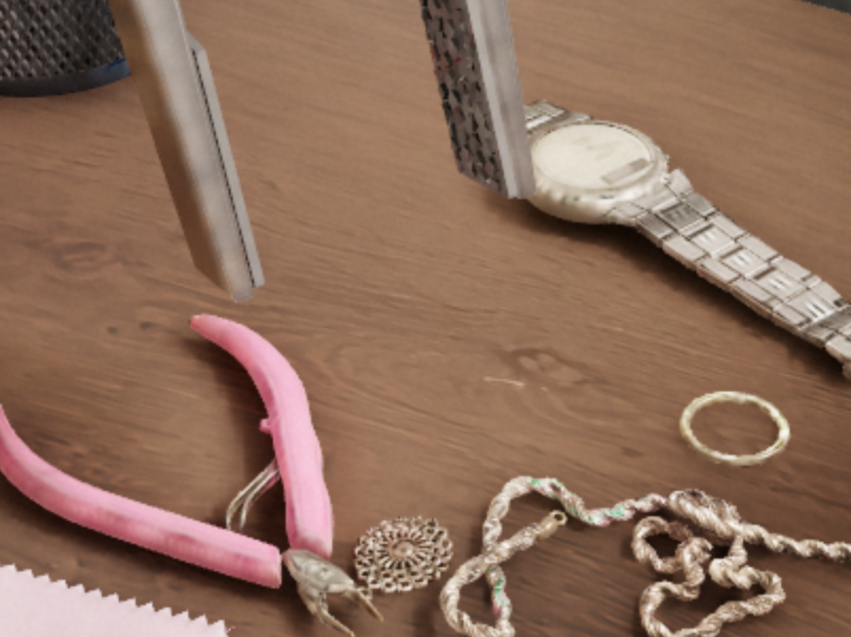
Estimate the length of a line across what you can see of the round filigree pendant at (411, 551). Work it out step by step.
Actual size ≈ 2.2 cm
Edge pixels: (351, 567), (452, 541)
Apparent size = √((452 - 351)² + (567 - 541)²) = 104 px
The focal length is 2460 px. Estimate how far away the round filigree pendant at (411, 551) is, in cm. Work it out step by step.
Distance = focal length × actual size / apparent size = 2460 × 2.2 / 104 = 52.0 cm
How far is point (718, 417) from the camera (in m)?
0.548
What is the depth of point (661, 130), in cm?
64.3
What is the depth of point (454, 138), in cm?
50.1
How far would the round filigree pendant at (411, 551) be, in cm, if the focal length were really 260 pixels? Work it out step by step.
Distance = focal length × actual size / apparent size = 260 × 2.2 / 104 = 5.5 cm
